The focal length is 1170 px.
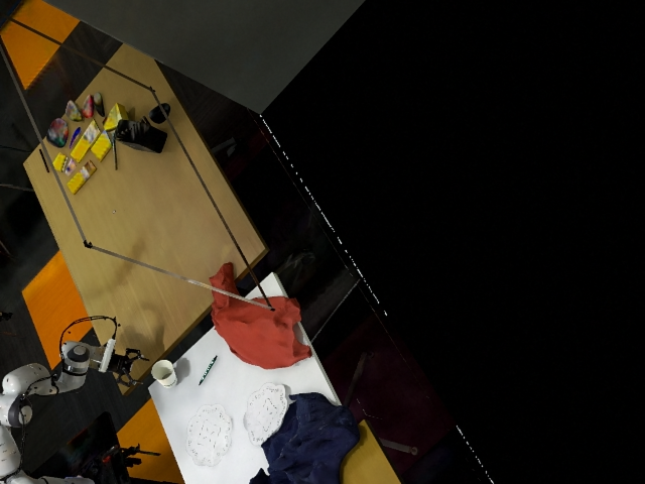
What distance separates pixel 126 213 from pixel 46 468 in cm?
115.1

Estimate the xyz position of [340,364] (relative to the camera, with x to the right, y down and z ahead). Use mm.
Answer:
(78, 541, 5146)

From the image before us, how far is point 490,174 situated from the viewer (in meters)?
4.92

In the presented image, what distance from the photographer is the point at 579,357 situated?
175.24 inches

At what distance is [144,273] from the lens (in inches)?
197.00

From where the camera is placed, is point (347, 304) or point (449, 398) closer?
point (449, 398)

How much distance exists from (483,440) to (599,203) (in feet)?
3.41

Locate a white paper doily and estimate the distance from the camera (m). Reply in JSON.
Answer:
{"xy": [257, 426], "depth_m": 4.395}

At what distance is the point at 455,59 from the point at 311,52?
836mm

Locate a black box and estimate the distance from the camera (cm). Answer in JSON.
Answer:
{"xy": [152, 140], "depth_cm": 508.6}

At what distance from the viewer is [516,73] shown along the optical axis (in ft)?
16.31

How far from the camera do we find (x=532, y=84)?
4.91 meters

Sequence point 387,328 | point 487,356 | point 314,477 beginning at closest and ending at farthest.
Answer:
point 314,477 → point 487,356 → point 387,328

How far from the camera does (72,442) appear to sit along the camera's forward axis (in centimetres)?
484.5

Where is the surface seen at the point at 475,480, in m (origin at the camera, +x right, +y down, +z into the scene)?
(0.601, 0.939, 4.590)

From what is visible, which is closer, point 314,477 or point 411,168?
point 314,477

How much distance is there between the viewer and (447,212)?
5.00m

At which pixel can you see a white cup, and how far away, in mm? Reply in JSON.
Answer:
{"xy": [160, 368], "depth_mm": 4690}

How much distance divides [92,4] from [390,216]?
1578mm

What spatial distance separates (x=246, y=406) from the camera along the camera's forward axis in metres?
4.46
